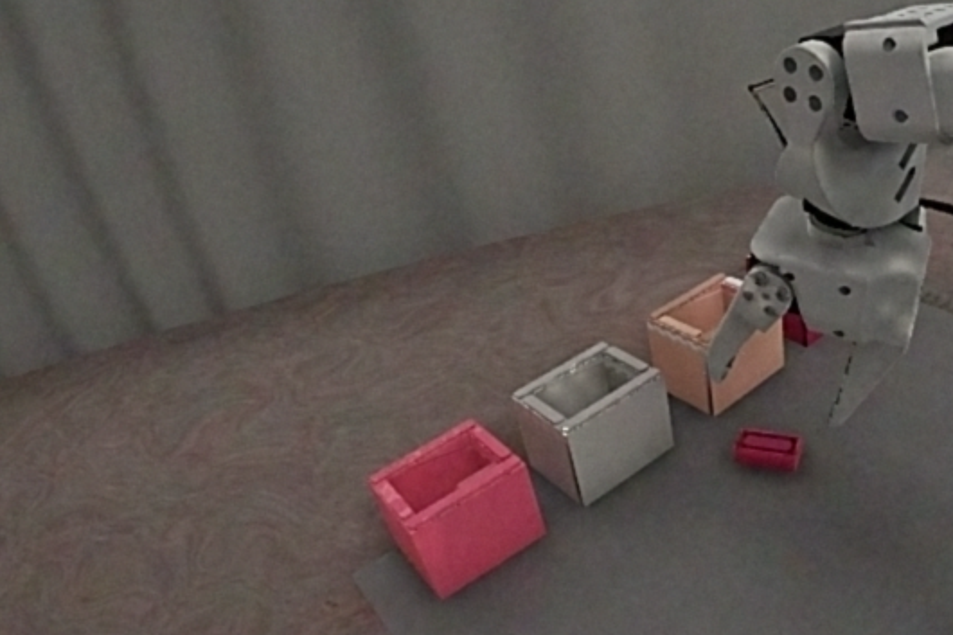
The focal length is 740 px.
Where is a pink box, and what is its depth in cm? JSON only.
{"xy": [468, 518], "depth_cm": 32.1}
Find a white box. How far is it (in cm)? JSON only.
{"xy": [563, 427], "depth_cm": 34.0}
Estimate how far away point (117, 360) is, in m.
0.667
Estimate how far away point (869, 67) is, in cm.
18.1
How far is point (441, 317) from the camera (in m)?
0.582
